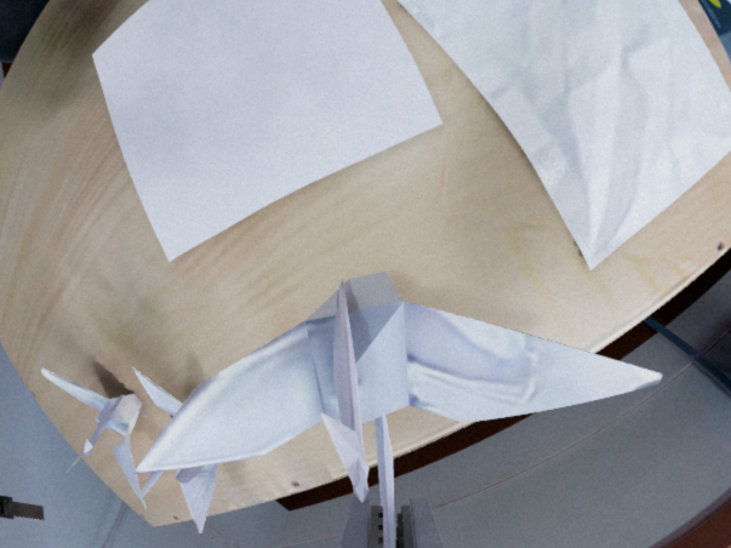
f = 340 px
**Report the depth value at the spot at (690, 197).**
161 millimetres

**Report the depth value at the spot at (138, 190).**
205 millimetres

**Report the depth value at the spot at (655, 209).**
168 millimetres

**Report the depth value at the origami crane at (443, 363).**
94 millimetres

**Report the depth value at the white paper square at (627, 118).**
156 millimetres

**Report the depth value at the spot at (166, 255).**
216 millimetres

